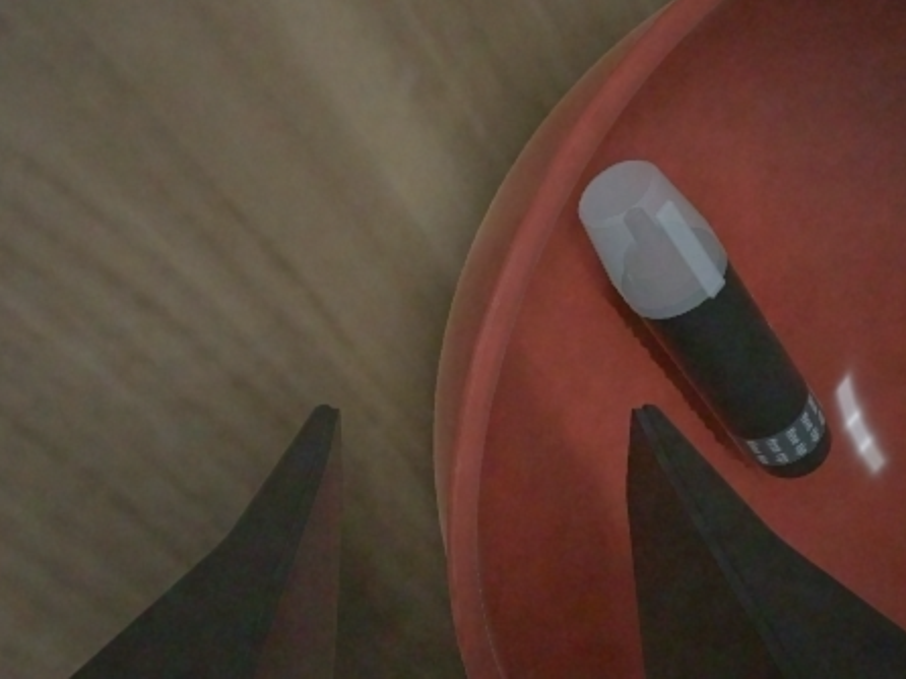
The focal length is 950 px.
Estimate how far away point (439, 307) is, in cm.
17.7
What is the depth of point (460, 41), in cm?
16.5
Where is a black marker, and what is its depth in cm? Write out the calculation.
Location: (738, 340)
Edges: (706, 405), (787, 353)
Apparent size = sqrt((787 - 706)^2 + (405 - 353)^2) = 96 px
Physical size: about 1.9 cm
Depth = focal length * physical size / apparent size = 950 * 1.9 / 96 = 18.8 cm
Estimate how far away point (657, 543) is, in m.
0.097
